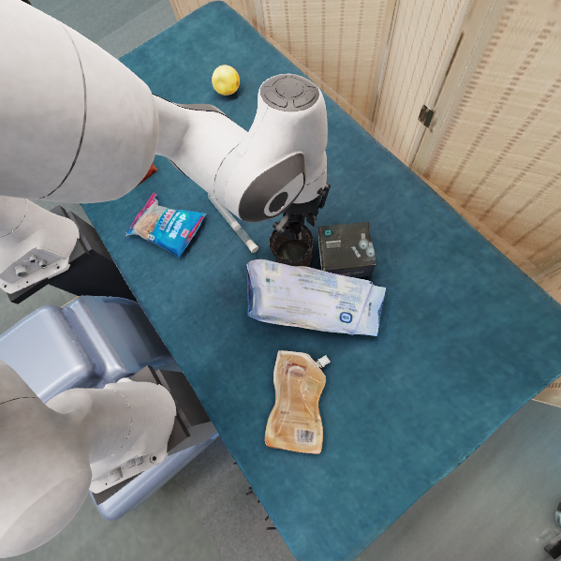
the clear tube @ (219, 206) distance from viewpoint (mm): 821
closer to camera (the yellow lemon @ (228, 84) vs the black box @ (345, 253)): black box
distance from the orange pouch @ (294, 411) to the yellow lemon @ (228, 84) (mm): 829
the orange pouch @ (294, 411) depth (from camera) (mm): 652
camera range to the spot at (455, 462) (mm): 613
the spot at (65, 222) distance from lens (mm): 828
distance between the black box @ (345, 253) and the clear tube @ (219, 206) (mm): 332
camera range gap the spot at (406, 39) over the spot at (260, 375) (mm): 133
